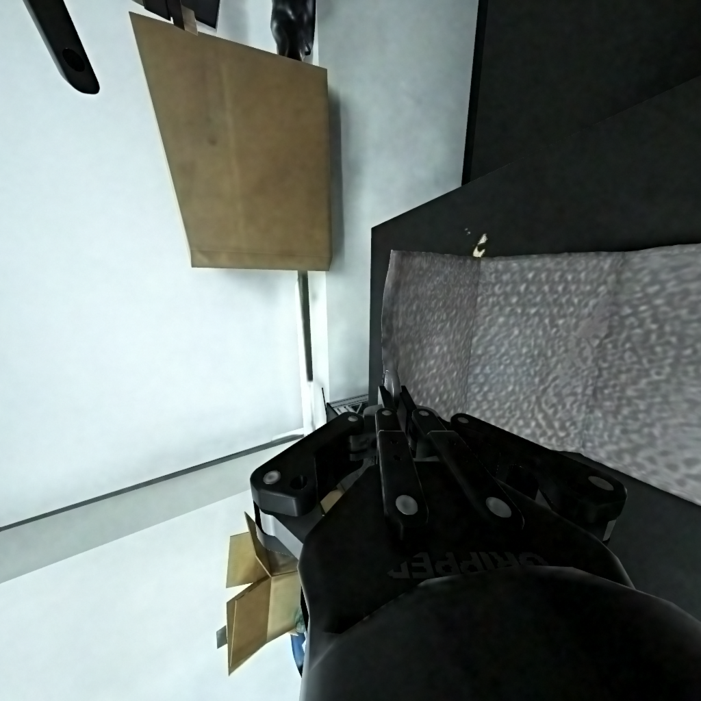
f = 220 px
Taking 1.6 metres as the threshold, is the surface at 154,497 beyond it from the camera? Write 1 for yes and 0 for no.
0
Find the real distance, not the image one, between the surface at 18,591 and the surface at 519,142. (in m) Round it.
2.10
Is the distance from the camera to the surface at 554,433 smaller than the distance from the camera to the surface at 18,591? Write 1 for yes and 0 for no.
1
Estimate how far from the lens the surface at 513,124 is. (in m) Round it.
0.88
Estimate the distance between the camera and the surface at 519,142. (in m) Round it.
0.87
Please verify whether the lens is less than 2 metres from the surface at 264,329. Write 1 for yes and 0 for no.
1
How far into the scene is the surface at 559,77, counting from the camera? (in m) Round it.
0.75
